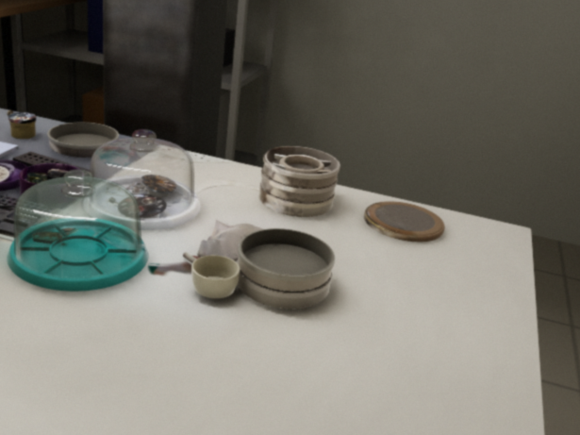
the shallow round container at (74, 139) depth estimate: 67.3 cm.
the round grey container at (290, 259) z-depth: 47.9 cm.
the teal tray at (68, 282) or the point at (484, 295) farther away: The point at (484, 295).
